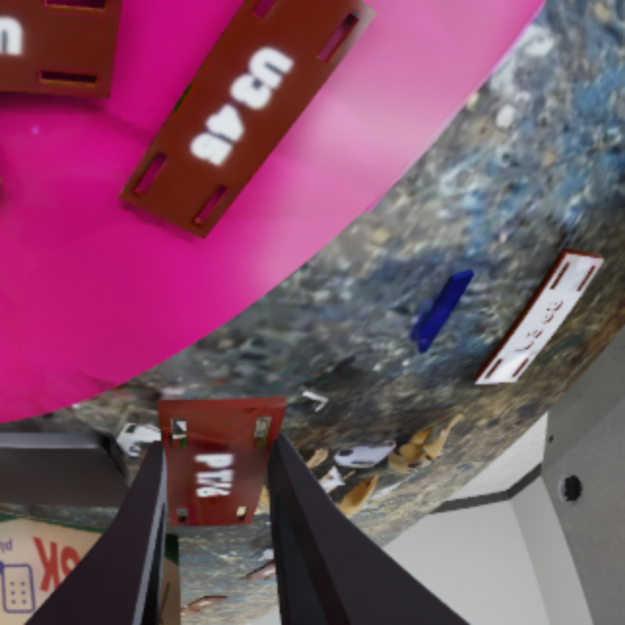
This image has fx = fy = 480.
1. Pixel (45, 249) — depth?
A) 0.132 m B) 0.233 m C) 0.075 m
A)
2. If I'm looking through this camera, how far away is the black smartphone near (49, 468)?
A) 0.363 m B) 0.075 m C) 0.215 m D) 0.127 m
C)
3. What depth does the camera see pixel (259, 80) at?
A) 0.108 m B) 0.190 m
A)
